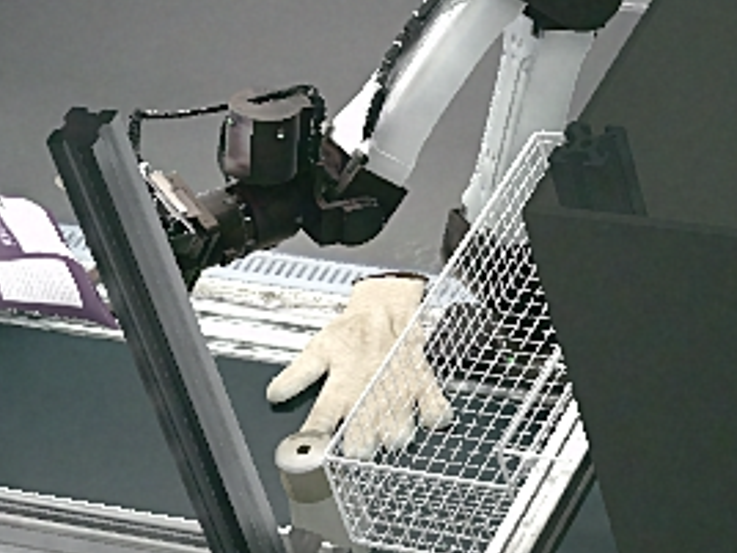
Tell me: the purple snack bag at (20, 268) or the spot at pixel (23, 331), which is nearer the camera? purple snack bag at (20, 268)
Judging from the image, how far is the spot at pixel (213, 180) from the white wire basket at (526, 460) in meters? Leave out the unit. 1.05
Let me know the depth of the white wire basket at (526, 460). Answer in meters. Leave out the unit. 2.38
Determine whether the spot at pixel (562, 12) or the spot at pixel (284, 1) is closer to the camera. spot at pixel (562, 12)
